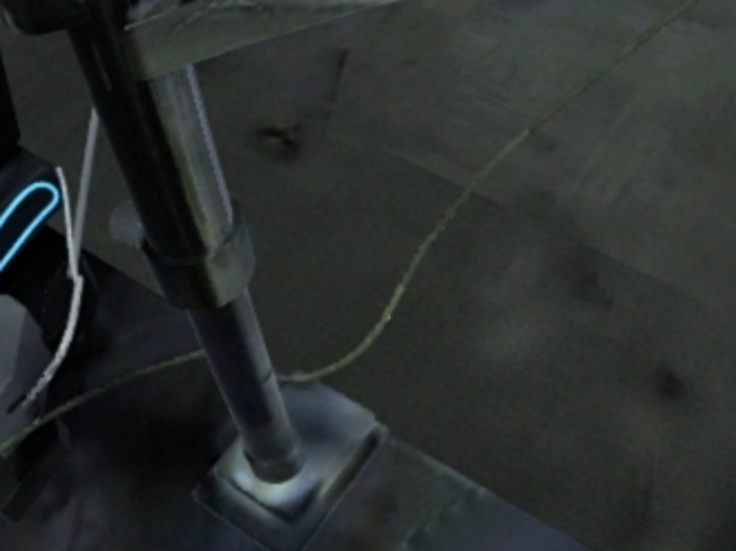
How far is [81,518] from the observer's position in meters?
0.453

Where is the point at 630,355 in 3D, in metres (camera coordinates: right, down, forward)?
(0.544, 0.164, 1.601)

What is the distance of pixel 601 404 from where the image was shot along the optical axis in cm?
153.8

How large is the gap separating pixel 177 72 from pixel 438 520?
0.310 meters

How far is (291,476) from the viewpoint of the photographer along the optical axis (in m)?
0.436

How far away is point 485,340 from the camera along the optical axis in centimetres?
165.1

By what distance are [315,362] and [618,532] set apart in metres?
0.695

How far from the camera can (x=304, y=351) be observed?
1.665 meters

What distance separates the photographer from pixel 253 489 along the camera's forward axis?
1.435 ft

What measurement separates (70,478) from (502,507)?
0.874ft

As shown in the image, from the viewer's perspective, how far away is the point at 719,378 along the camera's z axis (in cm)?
155.1

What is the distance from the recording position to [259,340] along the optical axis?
1.128 feet

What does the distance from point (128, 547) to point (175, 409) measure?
95 mm

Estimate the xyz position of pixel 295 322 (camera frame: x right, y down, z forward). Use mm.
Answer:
(-155, 100, 1712)

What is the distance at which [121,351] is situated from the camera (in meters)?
0.525

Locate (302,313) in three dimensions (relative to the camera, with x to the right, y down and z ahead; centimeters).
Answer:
(-14.2, 8.1, 172.5)

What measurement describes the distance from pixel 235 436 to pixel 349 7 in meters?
0.337

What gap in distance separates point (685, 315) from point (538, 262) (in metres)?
0.350
